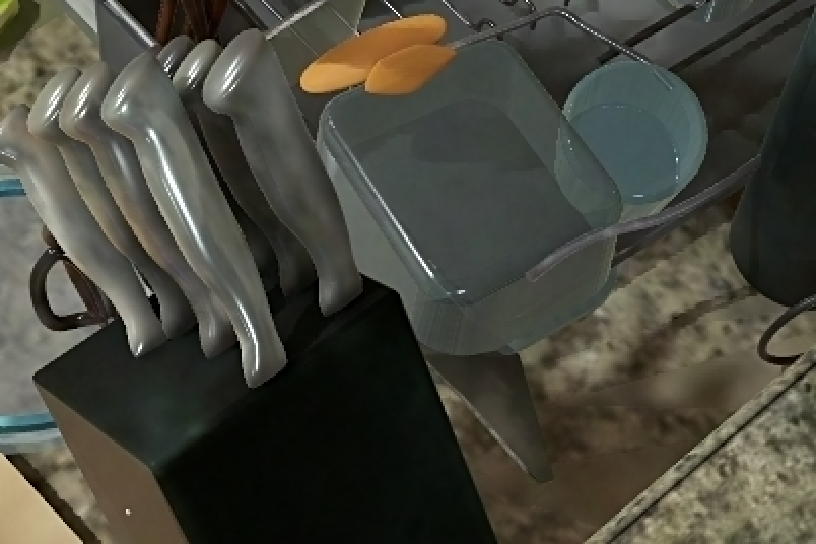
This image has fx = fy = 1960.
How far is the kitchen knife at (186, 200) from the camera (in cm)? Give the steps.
Actual size ~ 13.7 cm
Opposite edges: (122, 71), (274, 375)
Apparent size = sqrt((274 - 122)**2 + (375 - 71)**2) = 340 px
Distance = focal length * actual size / apparent size = 1960 * 13.7 / 340 = 79.0 cm
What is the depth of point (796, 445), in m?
0.934
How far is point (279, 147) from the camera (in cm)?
77.9
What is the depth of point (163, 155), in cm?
76.5
